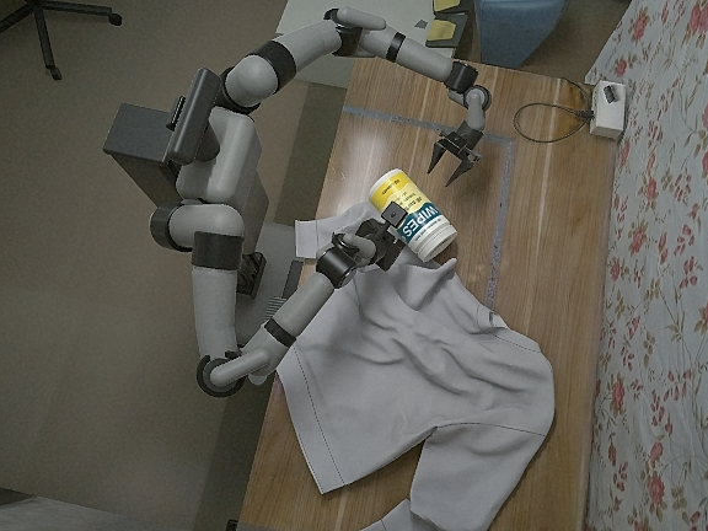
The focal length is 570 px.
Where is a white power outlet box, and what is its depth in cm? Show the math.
Location: (612, 98)
Endpoints: (605, 137), (610, 82)
Size in pixels = √((610 - 605)² + (137 - 82)²) = 55 px
Real size ≈ 14.7 cm
Distance = focal length · real size / size in pixels = 570 · 14.7 / 55 = 152.3 cm
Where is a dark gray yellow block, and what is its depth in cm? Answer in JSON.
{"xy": [444, 36], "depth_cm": 224.5}
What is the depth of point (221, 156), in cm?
110.7
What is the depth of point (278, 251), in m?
2.123
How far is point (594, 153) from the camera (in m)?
1.496
